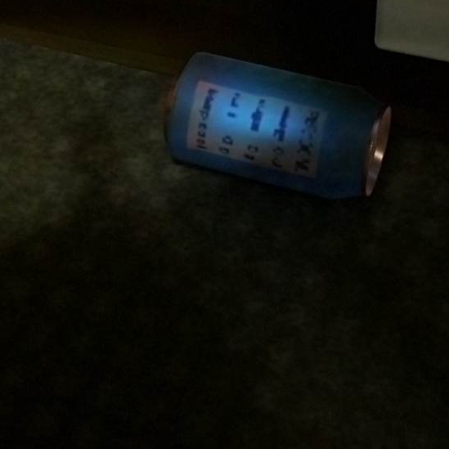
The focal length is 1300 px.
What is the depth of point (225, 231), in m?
0.75
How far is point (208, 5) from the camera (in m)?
0.80
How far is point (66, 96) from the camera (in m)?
0.83
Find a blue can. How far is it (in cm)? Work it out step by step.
Location: (237, 138)
Endpoints: (167, 98), (384, 152)
Size in the image = sqrt((384 - 167)^2 + (152 - 98)^2) = 224 px
True size ≈ 13.3 cm
Depth = focal length * true size / size in the image = 1300 * 13.3 / 224 = 77.2 cm
